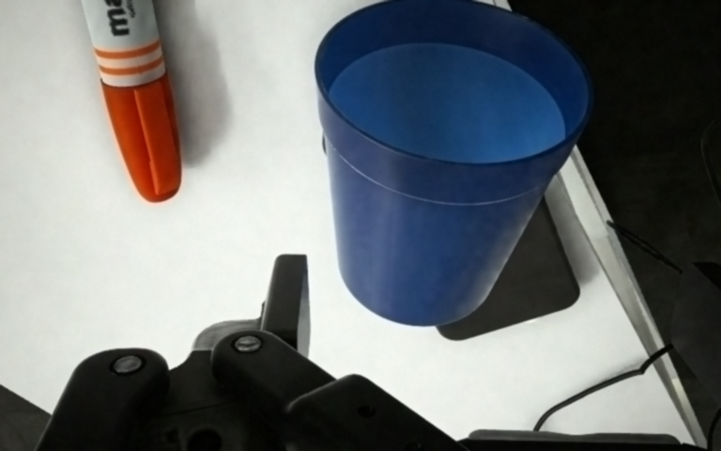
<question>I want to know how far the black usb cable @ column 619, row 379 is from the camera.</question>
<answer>355 mm, roughly.</answer>
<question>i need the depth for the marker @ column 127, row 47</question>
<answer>Roughly 210 mm.</answer>
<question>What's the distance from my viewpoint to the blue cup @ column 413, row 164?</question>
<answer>Depth: 161 mm.</answer>
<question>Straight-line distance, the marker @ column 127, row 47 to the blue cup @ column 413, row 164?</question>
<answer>Just about 107 mm.</answer>
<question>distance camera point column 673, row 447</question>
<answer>The camera is 94 mm from point column 673, row 447.</answer>
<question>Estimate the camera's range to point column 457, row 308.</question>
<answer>Point column 457, row 308 sits about 220 mm away.</answer>
